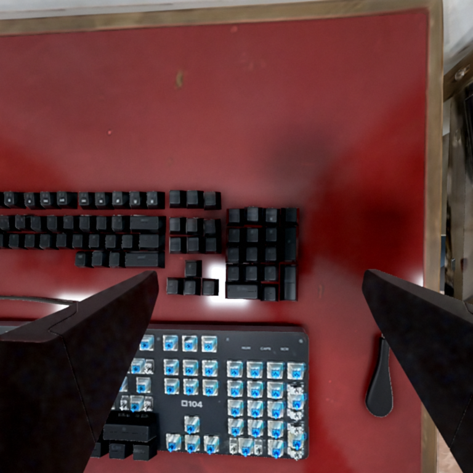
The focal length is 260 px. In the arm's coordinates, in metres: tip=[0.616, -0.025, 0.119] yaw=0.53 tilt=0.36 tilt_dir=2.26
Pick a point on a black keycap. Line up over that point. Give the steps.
Black keycap: at (231, 255)
Spot straight below the gripper: (259, 255)
Gap right in the image ≈ -0.027 m
Gap up in the image ≈ 0.001 m
Image right, in the arm's axes = (cos(yaw), sin(yaw)) = (cos(0.53), sin(0.53)) = (0.863, 0.506)
Image up, in the arm's axes = (-sin(yaw), cos(yaw)) = (-0.506, 0.863)
Move = gap right × image right + gap up × image up = -0.027 × (0.863, 0.506) + 0.001 × (-0.506, 0.863) = (-0.024, -0.013) m
Goal = tip + move = (0.616, -0.025) + (-0.024, -0.013) = (0.592, -0.038) m
Distance to move = √((-0.024)² + (-0.013)²) = 0.027 m
Already lined up (within 0.02 m)? 0.027 ≥ 0.02, so no
